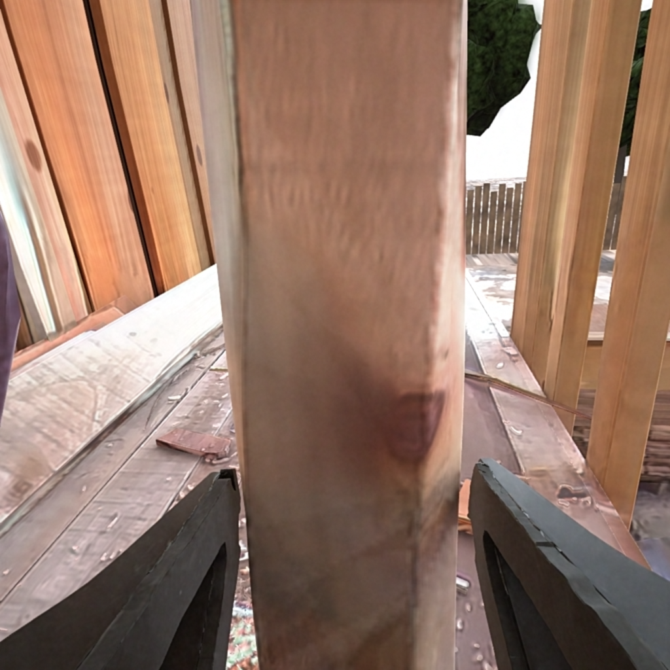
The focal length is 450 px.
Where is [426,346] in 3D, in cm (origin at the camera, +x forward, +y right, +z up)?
(7.8, 1.6, -0.2)

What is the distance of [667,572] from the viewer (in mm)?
782

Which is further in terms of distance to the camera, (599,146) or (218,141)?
(599,146)

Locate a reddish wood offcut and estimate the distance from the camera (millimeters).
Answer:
(178, 437), 559 millimeters

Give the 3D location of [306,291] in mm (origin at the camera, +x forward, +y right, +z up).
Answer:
(78, -5, 7)

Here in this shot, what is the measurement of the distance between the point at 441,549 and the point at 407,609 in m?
0.01

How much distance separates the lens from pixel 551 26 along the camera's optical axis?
59.6cm

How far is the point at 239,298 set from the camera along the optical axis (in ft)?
0.27

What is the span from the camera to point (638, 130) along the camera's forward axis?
0.38m

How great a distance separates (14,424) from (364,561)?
0.54 meters

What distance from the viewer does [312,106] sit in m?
0.07

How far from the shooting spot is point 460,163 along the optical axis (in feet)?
0.26

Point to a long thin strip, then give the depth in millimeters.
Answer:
[502,383], 634 millimeters

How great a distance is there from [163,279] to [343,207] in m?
1.01

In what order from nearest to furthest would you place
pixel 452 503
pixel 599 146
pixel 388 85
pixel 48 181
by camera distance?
pixel 388 85
pixel 452 503
pixel 599 146
pixel 48 181

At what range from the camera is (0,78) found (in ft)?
2.00

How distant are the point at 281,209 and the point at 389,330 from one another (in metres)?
0.03

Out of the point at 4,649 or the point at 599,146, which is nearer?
the point at 4,649

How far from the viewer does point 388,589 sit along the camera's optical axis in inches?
3.47
